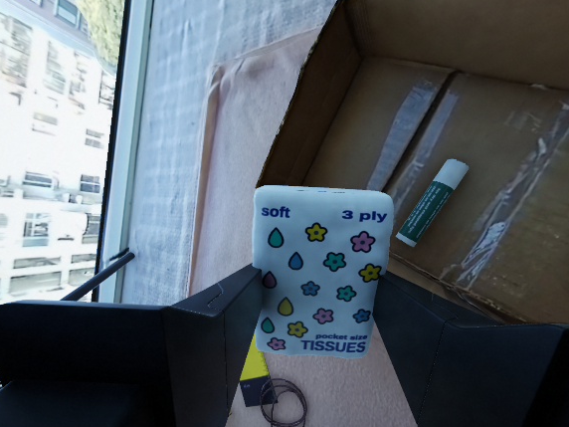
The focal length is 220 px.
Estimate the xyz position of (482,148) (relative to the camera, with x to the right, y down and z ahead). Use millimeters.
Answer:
(157, -51, 161)

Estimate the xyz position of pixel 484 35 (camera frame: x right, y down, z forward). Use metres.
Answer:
(0.135, -0.119, 0.137)

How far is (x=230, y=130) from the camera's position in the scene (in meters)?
0.311

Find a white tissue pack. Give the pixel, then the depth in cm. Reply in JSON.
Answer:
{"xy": [303, 290], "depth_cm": 9.0}

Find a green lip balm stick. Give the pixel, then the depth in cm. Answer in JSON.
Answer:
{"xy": [412, 234], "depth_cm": 16.6}

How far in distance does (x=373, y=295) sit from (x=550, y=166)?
17.2 cm

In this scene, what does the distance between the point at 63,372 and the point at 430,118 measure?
0.244m

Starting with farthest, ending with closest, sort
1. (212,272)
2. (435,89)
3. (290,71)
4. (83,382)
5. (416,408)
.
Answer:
(212,272)
(290,71)
(435,89)
(416,408)
(83,382)

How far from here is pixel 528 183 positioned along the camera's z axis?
0.146 meters

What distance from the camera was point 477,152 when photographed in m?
0.163

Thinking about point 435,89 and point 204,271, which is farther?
point 204,271

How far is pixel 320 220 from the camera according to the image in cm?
8.1

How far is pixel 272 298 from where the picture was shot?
92 millimetres

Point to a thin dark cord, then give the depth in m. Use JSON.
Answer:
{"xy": [303, 419], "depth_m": 0.223}

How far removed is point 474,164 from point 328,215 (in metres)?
0.163

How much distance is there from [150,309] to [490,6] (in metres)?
0.219

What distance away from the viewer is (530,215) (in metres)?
0.144

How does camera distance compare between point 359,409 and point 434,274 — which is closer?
point 434,274

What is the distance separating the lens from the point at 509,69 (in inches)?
5.78

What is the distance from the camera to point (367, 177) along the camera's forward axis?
20.6 centimetres
